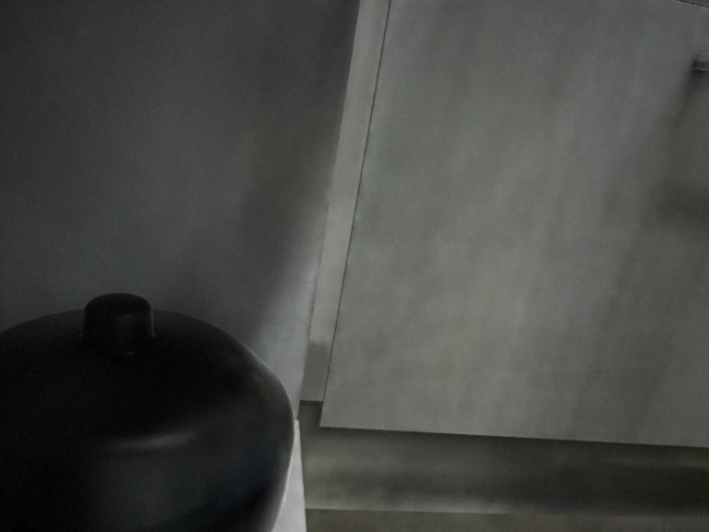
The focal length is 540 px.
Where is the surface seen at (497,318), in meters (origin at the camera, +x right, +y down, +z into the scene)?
(0.124, 0.045, 0.470)

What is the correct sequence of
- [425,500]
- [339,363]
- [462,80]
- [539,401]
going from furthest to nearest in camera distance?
[425,500]
[539,401]
[339,363]
[462,80]

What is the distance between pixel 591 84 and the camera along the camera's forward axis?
0.412 metres

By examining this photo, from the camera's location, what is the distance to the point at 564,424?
51.9 cm

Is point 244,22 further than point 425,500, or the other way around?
point 425,500

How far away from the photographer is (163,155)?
36.1 centimetres

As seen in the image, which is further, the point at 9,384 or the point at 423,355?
the point at 423,355

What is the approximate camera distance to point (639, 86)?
0.418m

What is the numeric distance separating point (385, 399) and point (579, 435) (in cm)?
20.1

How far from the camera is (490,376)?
48.9 cm

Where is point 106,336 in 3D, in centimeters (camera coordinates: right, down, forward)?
(-12.3, 3.5, 27.0)

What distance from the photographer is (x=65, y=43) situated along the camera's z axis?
33.2 cm

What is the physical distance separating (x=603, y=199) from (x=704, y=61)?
122 millimetres

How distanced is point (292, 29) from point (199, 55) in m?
0.061

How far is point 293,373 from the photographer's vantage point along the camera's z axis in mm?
430

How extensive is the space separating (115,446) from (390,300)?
0.260 m

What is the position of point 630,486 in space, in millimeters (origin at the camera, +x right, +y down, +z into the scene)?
(298, 238, 586)

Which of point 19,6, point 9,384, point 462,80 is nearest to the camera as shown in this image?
point 9,384

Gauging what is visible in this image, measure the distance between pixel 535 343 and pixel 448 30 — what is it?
27.3cm

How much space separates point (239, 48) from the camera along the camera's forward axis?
346 millimetres

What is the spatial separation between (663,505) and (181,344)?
578 millimetres

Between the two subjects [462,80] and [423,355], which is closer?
[462,80]

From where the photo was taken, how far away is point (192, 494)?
0.778ft
